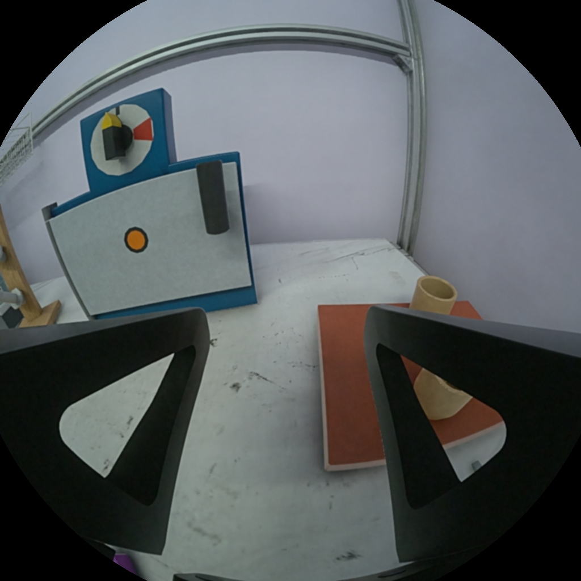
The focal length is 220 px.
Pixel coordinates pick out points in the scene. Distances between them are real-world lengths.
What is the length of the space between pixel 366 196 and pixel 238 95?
0.287m

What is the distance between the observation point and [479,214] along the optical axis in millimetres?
215

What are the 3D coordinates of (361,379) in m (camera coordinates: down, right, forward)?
(0.058, 0.046, 0.132)

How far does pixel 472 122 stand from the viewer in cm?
16.8

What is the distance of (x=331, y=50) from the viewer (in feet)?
0.685

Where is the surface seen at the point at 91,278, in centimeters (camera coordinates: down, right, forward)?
(-1.2, -19.6, 15.8)

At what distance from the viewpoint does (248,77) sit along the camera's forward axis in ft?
0.771

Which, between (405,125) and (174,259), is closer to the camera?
(174,259)

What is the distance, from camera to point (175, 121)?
262 millimetres

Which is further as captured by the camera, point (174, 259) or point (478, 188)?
point (478, 188)

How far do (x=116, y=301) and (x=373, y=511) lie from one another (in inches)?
10.74

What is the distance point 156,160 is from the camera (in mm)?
135

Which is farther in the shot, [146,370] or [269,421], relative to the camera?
[146,370]

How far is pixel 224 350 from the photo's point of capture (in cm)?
18.9

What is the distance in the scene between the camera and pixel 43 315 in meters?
0.203

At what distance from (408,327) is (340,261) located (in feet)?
0.926

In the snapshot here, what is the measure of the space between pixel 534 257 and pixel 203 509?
1.182 ft

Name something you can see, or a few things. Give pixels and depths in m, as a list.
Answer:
- furnace (179, 235): 0.167 m
